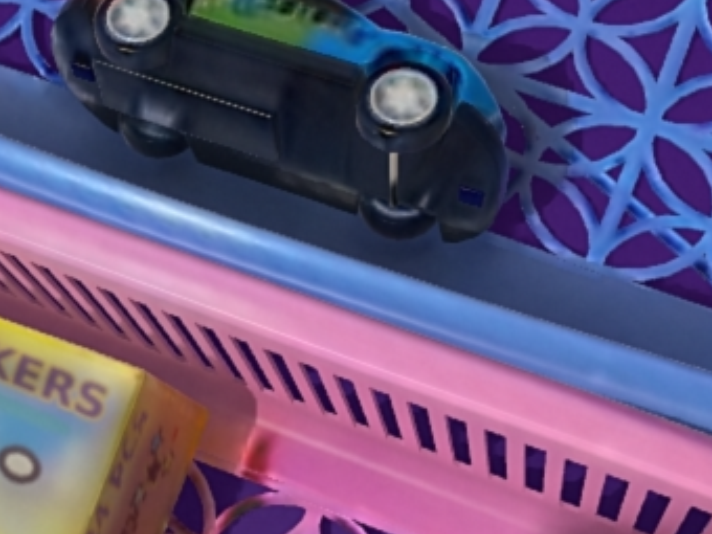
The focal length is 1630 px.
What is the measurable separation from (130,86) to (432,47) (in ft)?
0.144

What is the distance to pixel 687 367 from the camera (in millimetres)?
190

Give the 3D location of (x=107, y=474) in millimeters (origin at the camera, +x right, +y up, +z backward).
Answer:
(-31, -26, -205)

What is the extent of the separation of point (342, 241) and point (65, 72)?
0.156 ft

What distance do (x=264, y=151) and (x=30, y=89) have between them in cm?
4.4

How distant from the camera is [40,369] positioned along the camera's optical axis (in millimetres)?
209

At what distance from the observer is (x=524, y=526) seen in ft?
0.748

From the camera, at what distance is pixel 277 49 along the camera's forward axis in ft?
0.707

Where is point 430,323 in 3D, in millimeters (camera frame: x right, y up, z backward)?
(9, -7, -194)

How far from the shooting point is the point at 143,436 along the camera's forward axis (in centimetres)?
21.3

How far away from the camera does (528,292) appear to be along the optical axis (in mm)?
236

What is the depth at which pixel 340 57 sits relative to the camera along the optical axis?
0.709 ft

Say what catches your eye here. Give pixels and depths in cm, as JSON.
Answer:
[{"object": "toy car", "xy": [145, 59], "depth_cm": 22.1}, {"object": "yellow sticker box", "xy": [7, 394], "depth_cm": 20.8}]

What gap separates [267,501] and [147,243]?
2.03 inches

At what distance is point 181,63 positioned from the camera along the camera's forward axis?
0.223 metres
